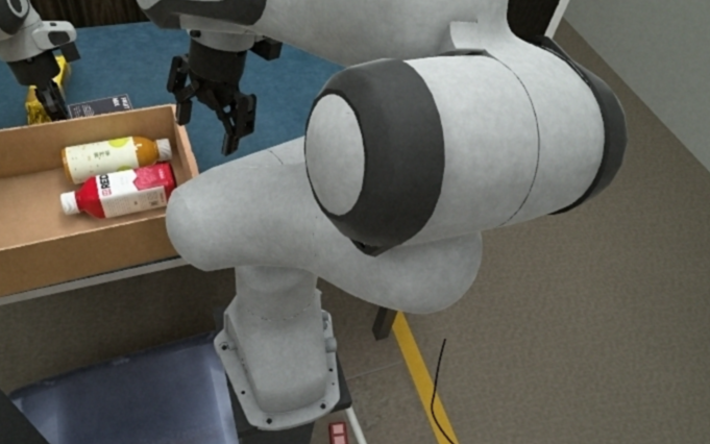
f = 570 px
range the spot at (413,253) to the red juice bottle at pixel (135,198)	0.7 metres.
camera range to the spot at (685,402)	1.8 metres.
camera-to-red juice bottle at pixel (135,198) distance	1.0 metres.
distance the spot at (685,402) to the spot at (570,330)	0.4 metres.
